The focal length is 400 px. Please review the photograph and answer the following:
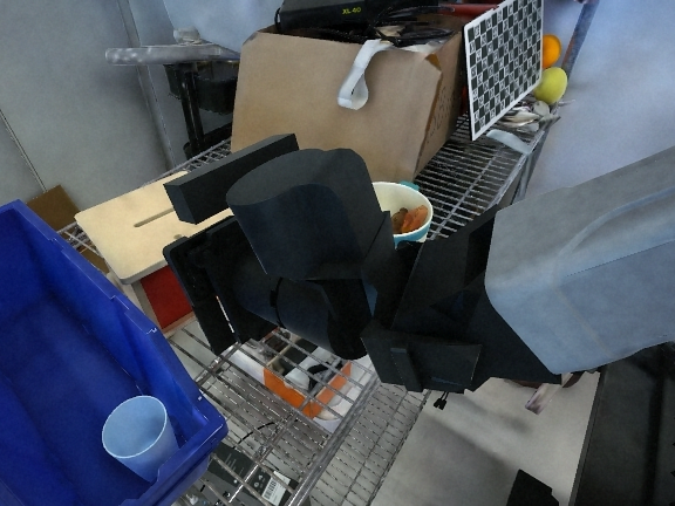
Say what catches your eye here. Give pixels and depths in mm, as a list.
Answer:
- silvery-white packaging [520, 120]: 819 mm
- checkerboard calibration board [490, 56]: 745 mm
- black cables [420, 24]: 659 mm
- white strap [361, 63]: 587 mm
- light blue cup [137, 425]: 328 mm

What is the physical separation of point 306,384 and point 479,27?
717mm

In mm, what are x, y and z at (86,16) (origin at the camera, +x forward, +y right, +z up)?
(1033, -698, 657)

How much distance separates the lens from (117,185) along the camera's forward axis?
1297mm

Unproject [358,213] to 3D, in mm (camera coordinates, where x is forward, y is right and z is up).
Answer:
(189, 9, 19)

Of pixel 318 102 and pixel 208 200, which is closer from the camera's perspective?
pixel 208 200

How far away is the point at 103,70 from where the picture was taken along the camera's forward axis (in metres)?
1.124

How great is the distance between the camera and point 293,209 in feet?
0.602

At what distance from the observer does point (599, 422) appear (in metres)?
0.359

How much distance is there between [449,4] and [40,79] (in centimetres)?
103.2

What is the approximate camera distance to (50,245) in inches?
14.98

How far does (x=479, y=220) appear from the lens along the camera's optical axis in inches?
8.24

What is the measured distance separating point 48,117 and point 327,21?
0.882 meters

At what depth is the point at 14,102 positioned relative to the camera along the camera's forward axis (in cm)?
95.9

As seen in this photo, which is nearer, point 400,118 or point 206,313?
point 206,313

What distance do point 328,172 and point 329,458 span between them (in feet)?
1.002

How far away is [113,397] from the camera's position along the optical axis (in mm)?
387
